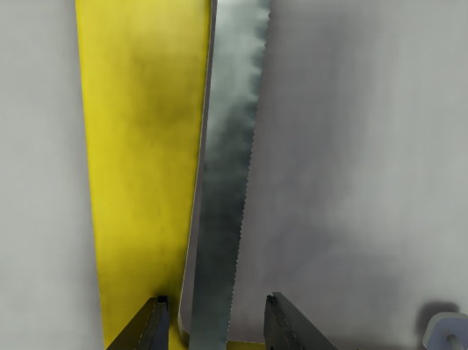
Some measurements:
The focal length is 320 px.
I need to move sideways to line up with the spot at pixel (87,77), and the move is 3 centimeters left.
In this camera frame, the fingers aim at the spot at pixel (240,57) once they move up.
Lining the jaws up with the spot at pixel (220,44) requires a translation of 0 centimeters right and 7 centimeters up.
Viewed through the wrist-mounted camera, the spot at pixel (87,77) is displaced vertically from the gripper's boresight by 7 centimeters up.
